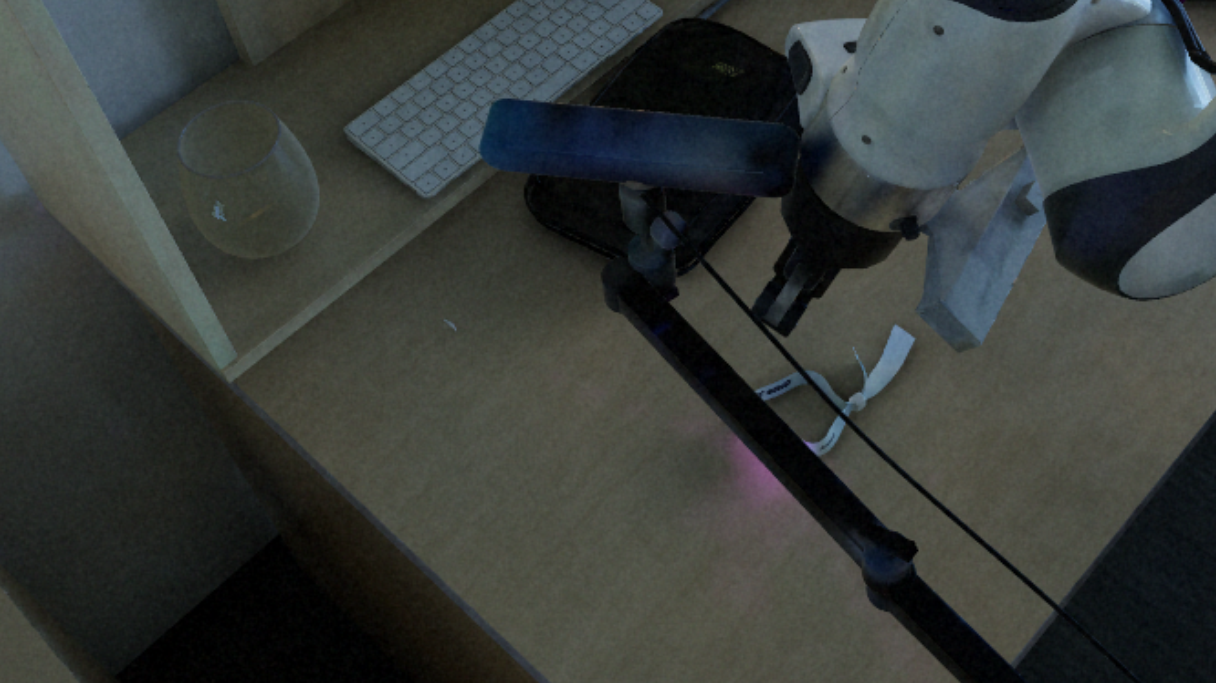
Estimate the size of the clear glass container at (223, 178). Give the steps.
Real size ≈ 12.0 cm
Edge pixels: (210, 107), (282, 251)
Size in the image = √((282 − 210)² + (251 − 107)²) = 161 px
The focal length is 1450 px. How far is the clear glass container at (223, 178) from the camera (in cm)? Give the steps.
Depth = focal length × real size ÷ size in the image = 1450 × 12.0 ÷ 161 = 108.1 cm
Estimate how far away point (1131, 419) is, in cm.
104.3
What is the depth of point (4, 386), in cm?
129.6
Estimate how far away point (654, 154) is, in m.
0.780
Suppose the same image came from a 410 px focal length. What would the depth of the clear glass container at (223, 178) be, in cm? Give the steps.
Depth = focal length × real size ÷ size in the image = 410 × 12.0 ÷ 161 = 30.6 cm
